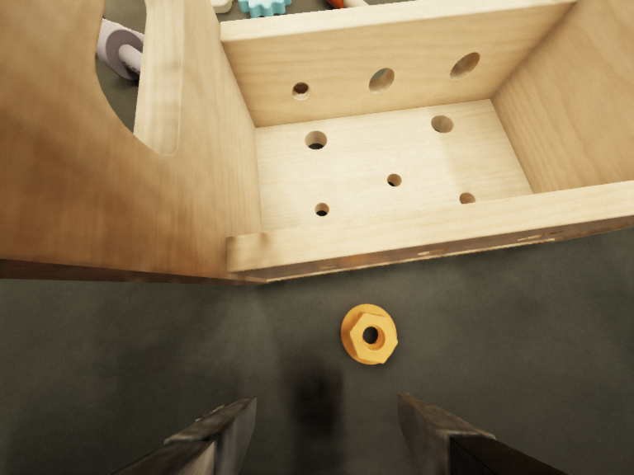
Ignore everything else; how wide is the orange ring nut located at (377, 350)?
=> It's about 3.2 centimetres across.
